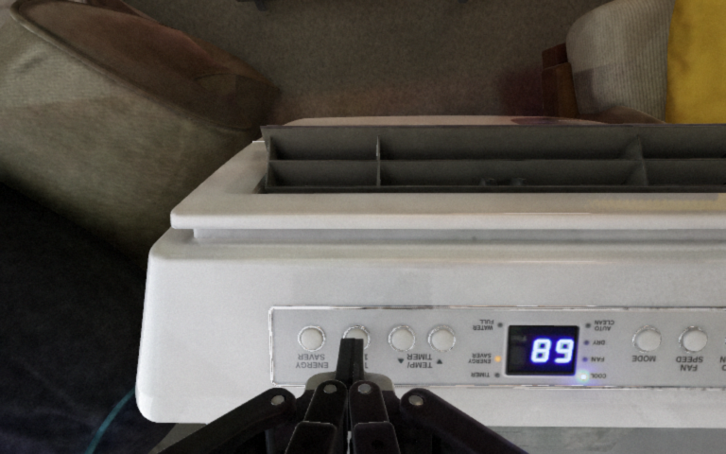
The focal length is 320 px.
[request] does the camera sit more than 340 millimetres from the spot at [626, 96]
(yes/no)
[reply] yes
[request] does the camera sit more than 140 millimetres from the spot at [288, 278]
(yes/no)
[reply] yes
[request] does the camera sit more than 200 millimetres from the spot at [424, 427]
(yes/no)
[reply] no
[request] does the camera sit more than 200 millimetres from the spot at [132, 203]
(yes/no)
[reply] yes
[request] does the camera sit more than 300 millimetres from the spot at [448, 342]
(yes/no)
[reply] no
